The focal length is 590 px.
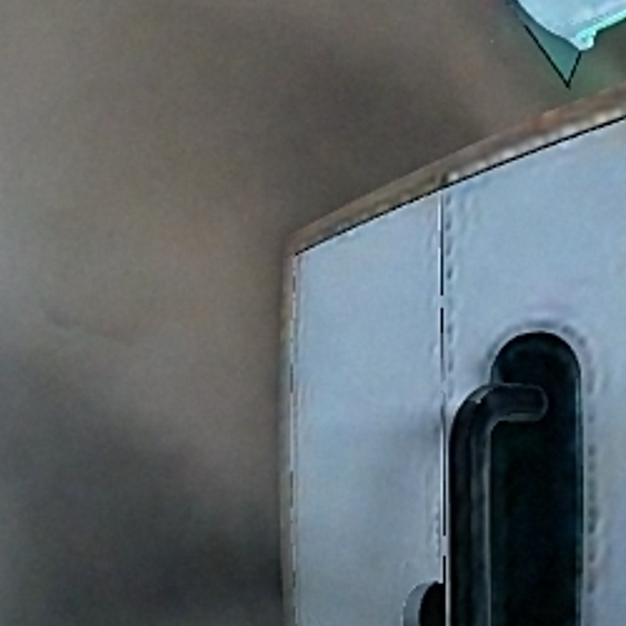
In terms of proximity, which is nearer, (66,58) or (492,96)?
(66,58)

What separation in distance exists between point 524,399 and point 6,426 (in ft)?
0.644

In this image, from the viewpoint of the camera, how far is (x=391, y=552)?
0.203m

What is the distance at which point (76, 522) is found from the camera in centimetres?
22.5

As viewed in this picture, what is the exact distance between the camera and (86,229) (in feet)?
0.818

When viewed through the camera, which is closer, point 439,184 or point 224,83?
point 439,184

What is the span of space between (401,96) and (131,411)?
25.7 centimetres

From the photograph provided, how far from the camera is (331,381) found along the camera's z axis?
249 mm

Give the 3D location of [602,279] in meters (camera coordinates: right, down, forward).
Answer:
(0.077, -0.010, 0.145)

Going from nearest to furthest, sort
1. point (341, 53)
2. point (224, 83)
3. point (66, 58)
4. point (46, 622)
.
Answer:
point (46, 622) → point (66, 58) → point (224, 83) → point (341, 53)

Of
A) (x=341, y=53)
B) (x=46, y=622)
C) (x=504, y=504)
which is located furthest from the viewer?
(x=341, y=53)

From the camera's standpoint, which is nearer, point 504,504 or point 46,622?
point 504,504

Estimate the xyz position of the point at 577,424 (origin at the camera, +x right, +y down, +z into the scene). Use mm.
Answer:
(70, 29, 143)

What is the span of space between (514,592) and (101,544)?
0.555 ft

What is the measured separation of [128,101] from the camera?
10.54 inches

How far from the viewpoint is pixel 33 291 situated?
23.3 cm

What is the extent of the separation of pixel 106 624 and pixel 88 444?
7.7 centimetres

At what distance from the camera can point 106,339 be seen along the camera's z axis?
0.247 metres

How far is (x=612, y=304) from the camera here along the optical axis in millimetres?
141

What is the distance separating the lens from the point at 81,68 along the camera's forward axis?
256 mm

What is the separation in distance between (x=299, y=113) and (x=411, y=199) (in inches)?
5.14

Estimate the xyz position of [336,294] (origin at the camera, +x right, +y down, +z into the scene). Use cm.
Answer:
(1.0, -0.8, 25.5)
